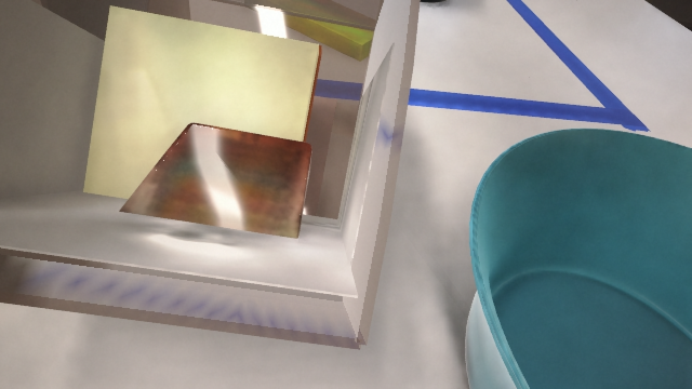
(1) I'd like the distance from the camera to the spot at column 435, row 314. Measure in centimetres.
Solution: 18.1 cm.
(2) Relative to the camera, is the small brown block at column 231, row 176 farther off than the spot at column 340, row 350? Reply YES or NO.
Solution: NO.
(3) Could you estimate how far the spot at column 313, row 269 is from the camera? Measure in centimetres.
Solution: 9.8 cm.
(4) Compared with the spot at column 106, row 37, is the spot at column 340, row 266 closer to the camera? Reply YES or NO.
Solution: YES.
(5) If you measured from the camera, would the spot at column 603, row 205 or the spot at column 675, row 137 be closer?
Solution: The spot at column 603, row 205.
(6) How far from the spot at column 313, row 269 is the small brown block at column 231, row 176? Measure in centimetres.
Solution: 5.4 cm.
